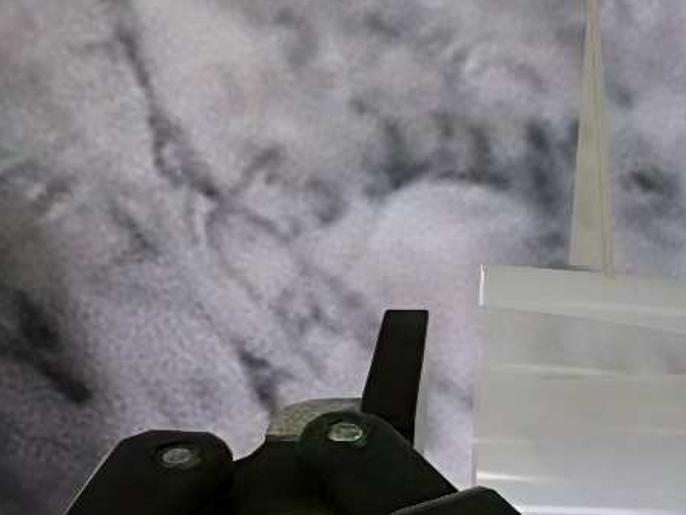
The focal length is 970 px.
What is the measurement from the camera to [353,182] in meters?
0.189

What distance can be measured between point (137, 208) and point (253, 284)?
0.027 metres

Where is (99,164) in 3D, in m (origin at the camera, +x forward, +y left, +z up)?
(0.194, 0.047, 0.018)

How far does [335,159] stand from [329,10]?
1.11 inches

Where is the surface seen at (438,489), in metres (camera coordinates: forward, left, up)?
(0.102, -0.010, -0.024)

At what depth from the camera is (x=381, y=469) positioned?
106 mm

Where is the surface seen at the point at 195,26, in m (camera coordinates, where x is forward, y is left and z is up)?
(0.183, 0.027, 0.043)

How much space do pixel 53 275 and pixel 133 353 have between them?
0.074ft

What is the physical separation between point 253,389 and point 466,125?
72 millimetres

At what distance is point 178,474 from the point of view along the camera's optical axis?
0.107 m

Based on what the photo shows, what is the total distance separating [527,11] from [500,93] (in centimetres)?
1.6

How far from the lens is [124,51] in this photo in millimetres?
186

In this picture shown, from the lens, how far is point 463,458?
20.7 centimetres

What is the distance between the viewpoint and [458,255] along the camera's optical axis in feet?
0.629

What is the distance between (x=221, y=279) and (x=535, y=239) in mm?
64

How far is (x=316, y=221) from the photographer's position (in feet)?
0.633

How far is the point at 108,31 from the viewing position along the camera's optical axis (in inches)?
7.29

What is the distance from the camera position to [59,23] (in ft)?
0.610
